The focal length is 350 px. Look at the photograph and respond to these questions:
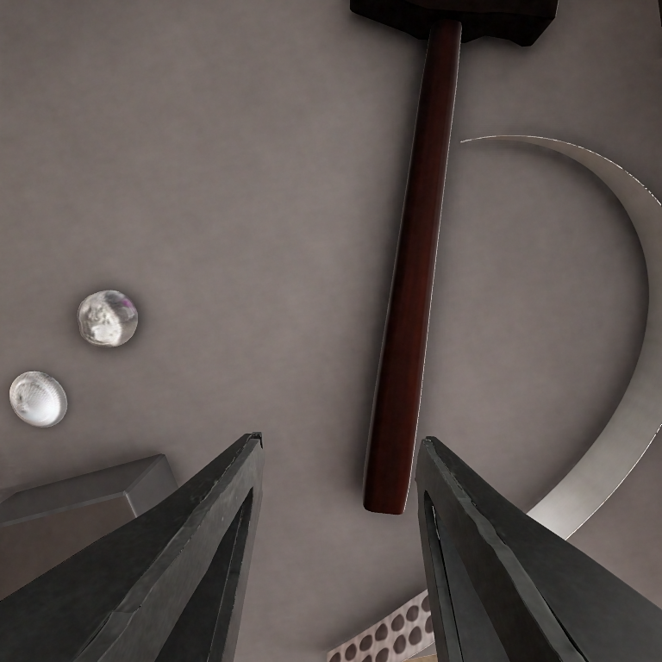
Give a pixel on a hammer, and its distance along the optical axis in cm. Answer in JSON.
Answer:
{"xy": [405, 291], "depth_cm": 14.5}

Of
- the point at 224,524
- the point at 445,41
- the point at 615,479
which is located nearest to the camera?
the point at 224,524

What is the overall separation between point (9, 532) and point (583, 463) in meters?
0.267

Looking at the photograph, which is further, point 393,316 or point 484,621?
point 393,316

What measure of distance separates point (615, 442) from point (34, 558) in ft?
0.883

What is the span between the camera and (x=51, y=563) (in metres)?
0.157

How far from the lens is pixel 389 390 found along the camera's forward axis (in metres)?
0.152

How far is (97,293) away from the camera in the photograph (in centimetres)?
16.3

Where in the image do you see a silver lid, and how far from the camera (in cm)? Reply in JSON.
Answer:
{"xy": [38, 396], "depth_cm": 17.2}

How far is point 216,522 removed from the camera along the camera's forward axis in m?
0.062

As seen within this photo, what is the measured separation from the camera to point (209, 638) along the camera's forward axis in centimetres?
7.0

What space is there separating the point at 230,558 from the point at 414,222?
0.417ft

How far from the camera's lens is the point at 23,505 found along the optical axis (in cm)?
16.8

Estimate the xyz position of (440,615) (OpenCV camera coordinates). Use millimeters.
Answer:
(23, 59, 72)

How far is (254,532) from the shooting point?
89mm

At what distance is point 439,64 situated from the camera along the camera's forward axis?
0.131m

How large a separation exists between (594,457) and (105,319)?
239mm

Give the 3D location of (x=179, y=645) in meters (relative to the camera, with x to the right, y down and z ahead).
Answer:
(-0.030, 0.063, 0.069)

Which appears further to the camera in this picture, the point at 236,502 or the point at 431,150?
the point at 431,150
